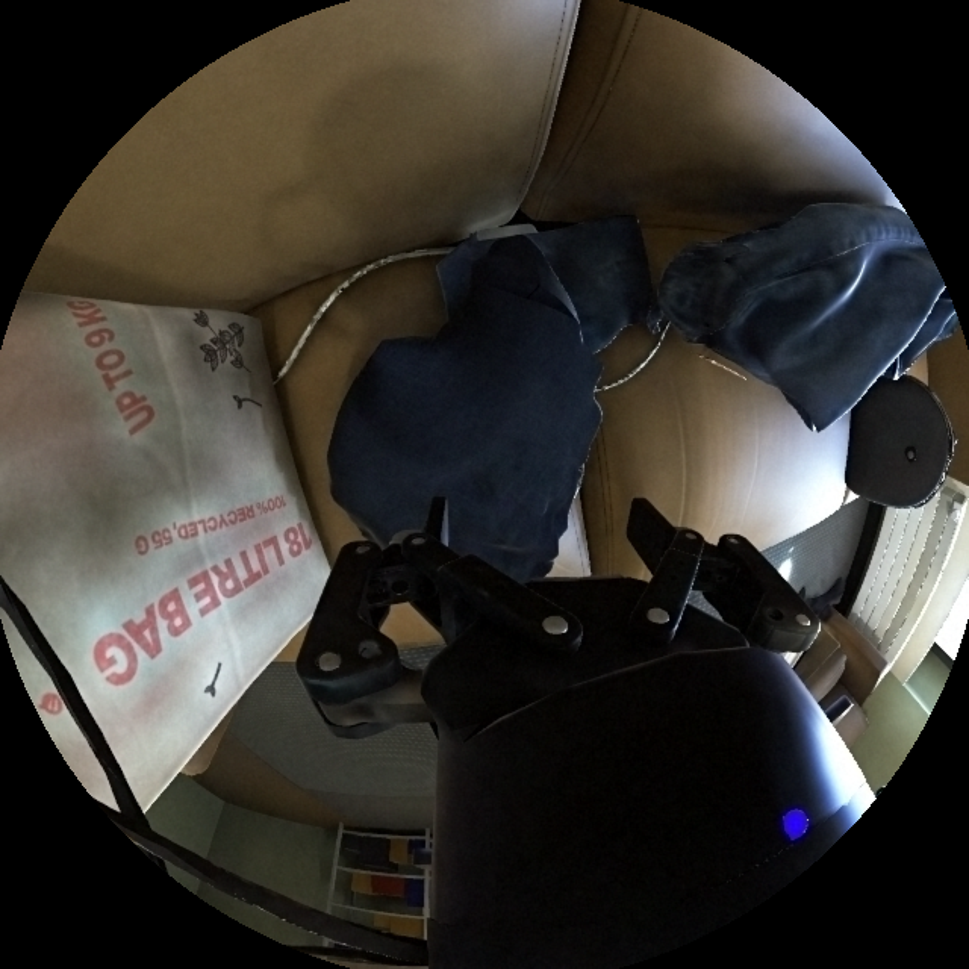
Would a 100mm advance of the TCP along its approach vector fall short of the denim trousers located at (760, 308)? -> no
For the gripper to line up with the denim trousers, what vertical move in the tool frame is needed? Answer in a sentence. -> On the wrist cam picture, the denim trousers are away from where the fingers aim, vertically, by 131mm up.
how to center the jaws on point (674, 332)? left or right, up or down, how much
Answer in a sentence. -> For the TCP to aim directly at point (674, 332), the required in-plane correction is 180mm right and 112mm up.
how much distance between gripper fingers and point (283, 197)
Answer in a sentence. -> Point (283, 197) sits 232mm from the gripper's fingertips.
